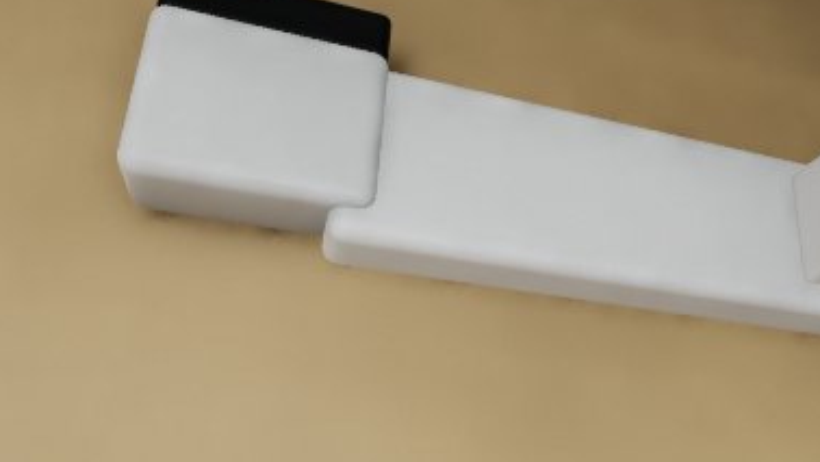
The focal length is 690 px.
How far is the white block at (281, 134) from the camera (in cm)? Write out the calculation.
Real size ~ 7.8 cm
Edges: (130, 100), (379, 157)
Size in the image = sqrt((379 - 130)**2 + (157 - 100)**2) = 255 px
Depth = focal length * real size / size in the image = 690 * 7.8 / 255 = 21.1 cm
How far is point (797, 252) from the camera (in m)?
0.282
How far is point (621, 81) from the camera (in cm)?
32.2
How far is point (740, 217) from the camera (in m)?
0.279
